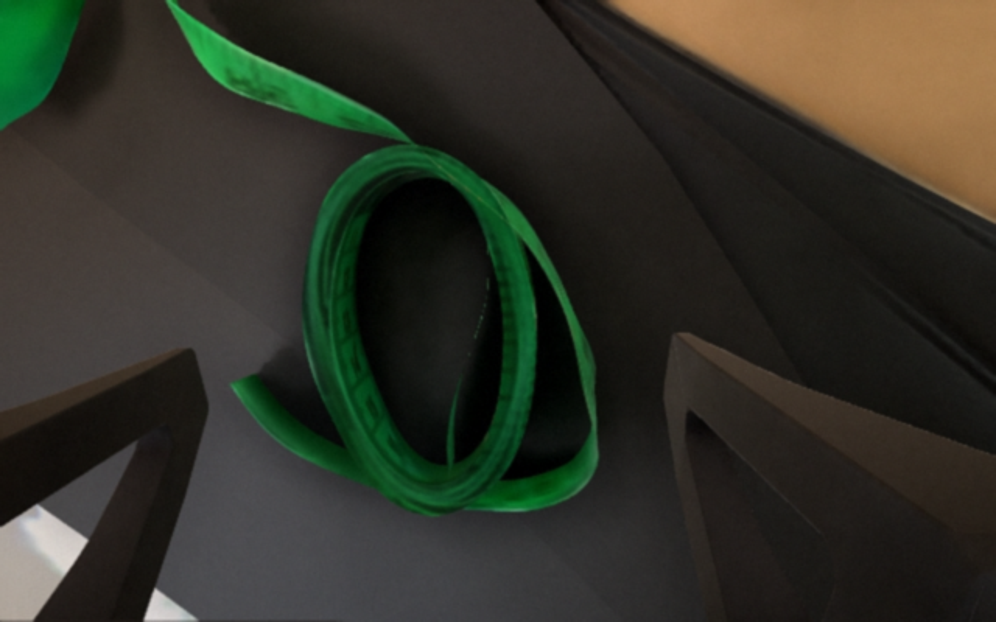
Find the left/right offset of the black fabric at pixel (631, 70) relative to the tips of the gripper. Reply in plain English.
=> The off-center distance of the black fabric at pixel (631, 70) from the gripper centerline is 0.043m to the right.
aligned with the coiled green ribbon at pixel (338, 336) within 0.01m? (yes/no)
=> No.
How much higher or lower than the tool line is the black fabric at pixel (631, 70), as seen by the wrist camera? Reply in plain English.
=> The vertical component of the black fabric at pixel (631, 70)'s offset from the gripper axis, in the wrist image, is 0.037m up.
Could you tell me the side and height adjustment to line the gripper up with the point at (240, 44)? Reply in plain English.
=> To aim the arm at the point at (240, 44), jog it 0.047m to the left and 0.043m up.
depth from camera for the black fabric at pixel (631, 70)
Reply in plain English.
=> The camera is separated from the black fabric at pixel (631, 70) by 0.170m.
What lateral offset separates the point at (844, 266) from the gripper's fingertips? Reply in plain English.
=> To line the gripper up with the point at (844, 266), it needs to move 0.093m to the right.
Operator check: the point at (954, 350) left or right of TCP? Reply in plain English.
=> Aligning the TCP with the point at (954, 350) requires a shift to the right.
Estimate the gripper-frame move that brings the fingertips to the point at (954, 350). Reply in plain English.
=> The hand-frame displacement from the fingertips to the point at (954, 350) is 0.120m to the right, 0.020m down and 0.036m forward.
